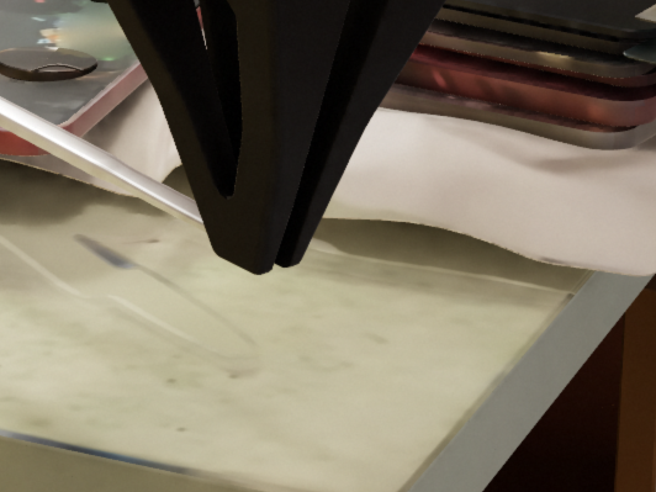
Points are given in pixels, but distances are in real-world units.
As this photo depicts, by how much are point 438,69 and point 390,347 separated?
0.097m

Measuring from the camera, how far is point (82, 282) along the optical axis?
562mm

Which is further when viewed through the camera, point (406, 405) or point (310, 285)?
point (310, 285)

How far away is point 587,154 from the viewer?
0.580 m

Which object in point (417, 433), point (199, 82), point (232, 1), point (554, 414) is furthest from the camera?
point (554, 414)

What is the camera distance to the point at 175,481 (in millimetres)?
478

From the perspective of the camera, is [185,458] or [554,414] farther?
[554,414]

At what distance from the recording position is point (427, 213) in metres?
0.566

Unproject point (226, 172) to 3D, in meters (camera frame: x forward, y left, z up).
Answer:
(0.457, 0.019, 0.014)

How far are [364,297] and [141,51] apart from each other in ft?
0.392

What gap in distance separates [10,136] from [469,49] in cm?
11.3

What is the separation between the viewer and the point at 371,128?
593 millimetres

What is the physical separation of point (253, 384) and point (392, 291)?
0.057m

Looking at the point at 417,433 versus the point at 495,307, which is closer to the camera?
the point at 417,433

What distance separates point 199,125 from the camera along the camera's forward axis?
0.454m

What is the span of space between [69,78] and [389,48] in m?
0.203

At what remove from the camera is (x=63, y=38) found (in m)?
0.652

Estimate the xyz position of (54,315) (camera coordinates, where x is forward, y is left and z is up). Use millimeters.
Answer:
(546, 61, -15)

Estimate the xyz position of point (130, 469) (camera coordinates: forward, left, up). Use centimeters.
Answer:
(48.1, 3.9, -4.4)

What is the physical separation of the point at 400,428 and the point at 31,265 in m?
0.119

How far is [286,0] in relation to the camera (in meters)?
0.408

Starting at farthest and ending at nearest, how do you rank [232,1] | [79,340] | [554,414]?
1. [554,414]
2. [79,340]
3. [232,1]

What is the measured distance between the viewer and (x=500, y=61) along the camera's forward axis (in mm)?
597
